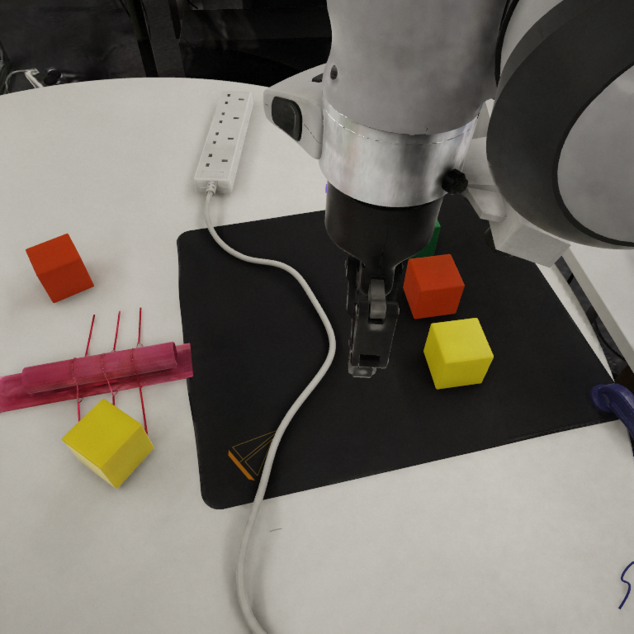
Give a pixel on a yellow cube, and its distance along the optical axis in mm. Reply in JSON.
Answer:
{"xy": [111, 456], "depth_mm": 460}

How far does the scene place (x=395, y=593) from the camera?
43.9cm

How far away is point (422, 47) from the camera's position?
23.2cm

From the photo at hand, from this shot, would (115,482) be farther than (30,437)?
No

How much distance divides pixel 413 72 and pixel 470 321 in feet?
1.121

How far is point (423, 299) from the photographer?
0.582 m

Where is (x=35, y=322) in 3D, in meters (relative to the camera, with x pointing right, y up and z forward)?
(-0.322, -0.006, 0.613)

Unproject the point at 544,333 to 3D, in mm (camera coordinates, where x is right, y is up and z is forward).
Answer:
(254, -18, 599)

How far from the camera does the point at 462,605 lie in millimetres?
434

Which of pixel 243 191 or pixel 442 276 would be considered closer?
pixel 442 276

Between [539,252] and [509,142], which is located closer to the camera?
[509,142]

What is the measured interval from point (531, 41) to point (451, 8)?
61mm

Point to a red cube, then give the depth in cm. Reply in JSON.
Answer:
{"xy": [423, 289], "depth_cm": 57.2}

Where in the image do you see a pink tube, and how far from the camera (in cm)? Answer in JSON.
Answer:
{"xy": [81, 372], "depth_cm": 54.0}

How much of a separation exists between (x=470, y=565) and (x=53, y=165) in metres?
0.758

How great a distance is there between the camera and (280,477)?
49.7 cm

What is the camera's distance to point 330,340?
0.583 metres

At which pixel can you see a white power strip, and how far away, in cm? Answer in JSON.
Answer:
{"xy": [229, 120], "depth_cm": 82.4}

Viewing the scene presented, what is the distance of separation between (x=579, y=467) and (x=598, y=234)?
391 millimetres

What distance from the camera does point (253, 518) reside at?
459 millimetres

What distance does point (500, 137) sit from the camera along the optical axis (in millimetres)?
188
